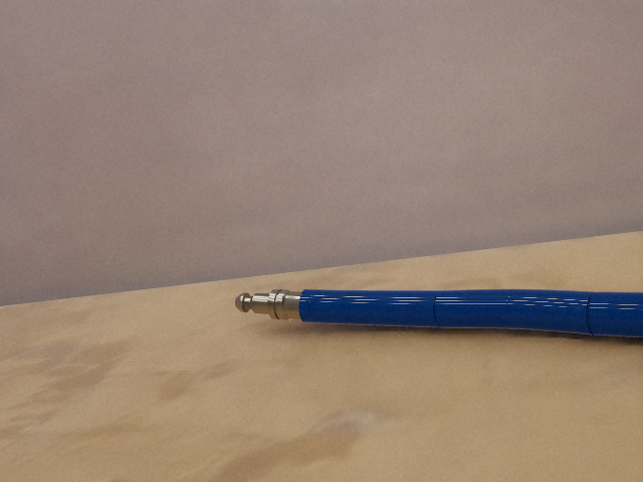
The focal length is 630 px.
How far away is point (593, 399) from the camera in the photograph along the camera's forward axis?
14.9cm

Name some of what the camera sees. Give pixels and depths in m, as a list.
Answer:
- blue cable [466,314]: 0.196 m

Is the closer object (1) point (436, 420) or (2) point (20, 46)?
(1) point (436, 420)

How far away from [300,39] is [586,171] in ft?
0.458

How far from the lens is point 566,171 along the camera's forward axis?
269 mm

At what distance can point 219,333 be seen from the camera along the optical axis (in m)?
0.254

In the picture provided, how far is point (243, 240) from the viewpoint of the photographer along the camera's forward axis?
1.106ft

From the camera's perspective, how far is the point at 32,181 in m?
0.379

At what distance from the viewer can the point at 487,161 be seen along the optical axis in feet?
0.916

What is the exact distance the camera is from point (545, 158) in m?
0.270

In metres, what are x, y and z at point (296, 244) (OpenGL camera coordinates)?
(-0.013, -0.002, -0.326)

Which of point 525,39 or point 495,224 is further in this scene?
point 495,224

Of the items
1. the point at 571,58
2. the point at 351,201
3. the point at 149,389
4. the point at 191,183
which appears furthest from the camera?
the point at 191,183

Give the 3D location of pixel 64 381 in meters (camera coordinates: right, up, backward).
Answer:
(-0.099, -0.054, -0.243)

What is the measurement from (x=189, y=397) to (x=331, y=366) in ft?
0.152

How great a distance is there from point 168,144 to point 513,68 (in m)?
0.178

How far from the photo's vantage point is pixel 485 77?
0.269 m

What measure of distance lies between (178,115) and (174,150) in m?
0.019
